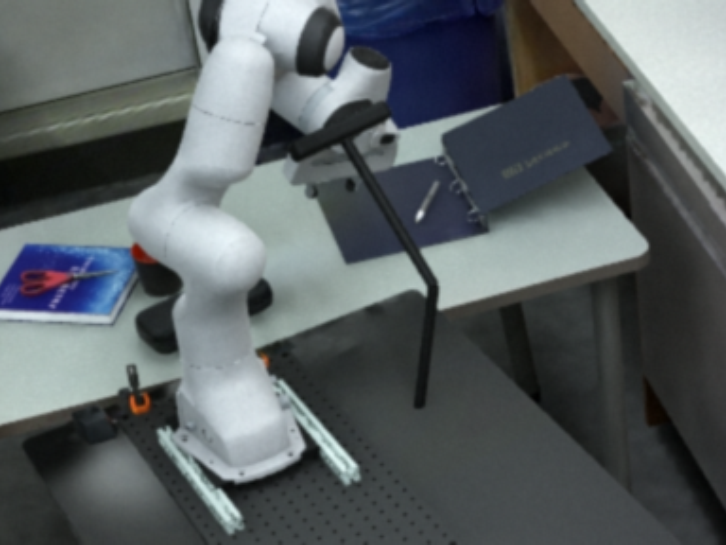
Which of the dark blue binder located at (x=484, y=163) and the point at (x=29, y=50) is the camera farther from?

point at (x=29, y=50)

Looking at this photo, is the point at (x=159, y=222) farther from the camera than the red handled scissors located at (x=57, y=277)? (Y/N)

N

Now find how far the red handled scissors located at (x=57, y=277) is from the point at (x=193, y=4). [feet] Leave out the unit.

5.5

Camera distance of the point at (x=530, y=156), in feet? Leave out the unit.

13.5

